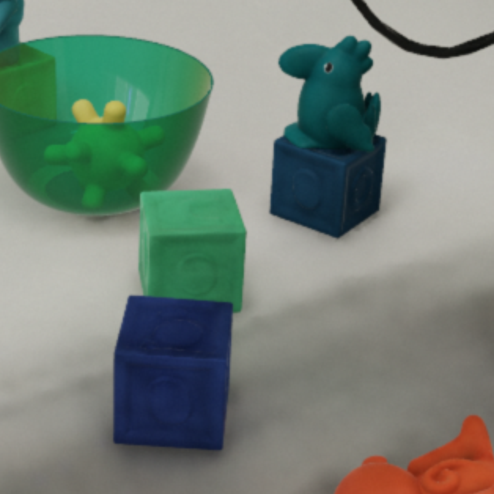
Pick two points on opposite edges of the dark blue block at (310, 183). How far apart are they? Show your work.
Real size: about 7.4 cm
Endpoints: (272, 181), (381, 188)
Size in the image = sqrt((381 - 272)^2 + (188 - 181)^2) = 109 px
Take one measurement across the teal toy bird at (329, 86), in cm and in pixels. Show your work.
Real size: about 6.5 cm
Endpoints: (327, 47), (334, 149)
Size in the image = sqrt((334 - 327)^2 + (149 - 47)^2) = 102 px
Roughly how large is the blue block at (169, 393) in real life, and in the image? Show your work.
Real size: about 7.4 cm
Endpoints: (166, 446), (176, 299)
Size in the image = sqrt((176 - 166)^2 + (446 - 299)^2) = 147 px
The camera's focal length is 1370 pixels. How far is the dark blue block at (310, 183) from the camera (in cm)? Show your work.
Distance = focal length * real size / size in the image = 1370 * 7.4 / 109 = 93.0 cm
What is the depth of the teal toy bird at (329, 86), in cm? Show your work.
Distance = focal length * real size / size in the image = 1370 * 6.5 / 102 = 87.3 cm
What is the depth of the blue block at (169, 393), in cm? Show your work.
Distance = focal length * real size / size in the image = 1370 * 7.4 / 147 = 69.0 cm
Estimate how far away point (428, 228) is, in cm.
90.6
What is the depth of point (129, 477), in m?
0.65
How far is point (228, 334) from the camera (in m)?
0.67
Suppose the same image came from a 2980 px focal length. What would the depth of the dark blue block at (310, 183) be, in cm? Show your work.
Distance = focal length * real size / size in the image = 2980 * 7.4 / 109 = 202.3 cm
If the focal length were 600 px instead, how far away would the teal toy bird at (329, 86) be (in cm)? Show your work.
Distance = focal length * real size / size in the image = 600 * 6.5 / 102 = 38.2 cm
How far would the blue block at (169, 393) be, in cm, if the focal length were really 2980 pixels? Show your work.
Distance = focal length * real size / size in the image = 2980 * 7.4 / 147 = 150.0 cm
